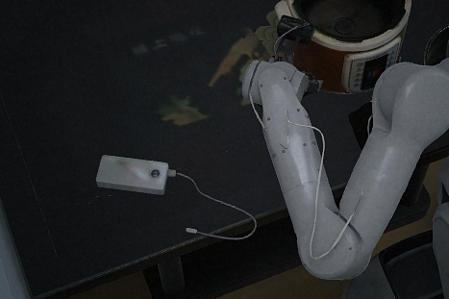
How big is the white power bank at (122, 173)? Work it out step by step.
Real span ≈ 15.3 cm
Edges: (98, 170), (167, 179)
Span in pixels = √((167 − 98)² + (179 − 170)²) = 70 px
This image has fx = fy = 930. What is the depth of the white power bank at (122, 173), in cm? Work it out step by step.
Depth = focal length × real span ÷ span in pixels = 930 × 15.3 ÷ 70 = 203.3 cm
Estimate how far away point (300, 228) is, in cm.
156.2
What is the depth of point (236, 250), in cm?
271.9
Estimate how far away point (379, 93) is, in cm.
155.9
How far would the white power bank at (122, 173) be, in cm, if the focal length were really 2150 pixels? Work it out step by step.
Depth = focal length × real span ÷ span in pixels = 2150 × 15.3 ÷ 70 = 469.9 cm
